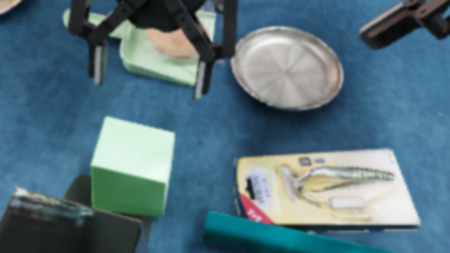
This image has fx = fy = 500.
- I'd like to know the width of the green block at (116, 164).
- approx. 70 mm
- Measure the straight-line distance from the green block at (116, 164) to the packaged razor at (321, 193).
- approx. 219 mm
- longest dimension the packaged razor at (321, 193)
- approx. 184 mm
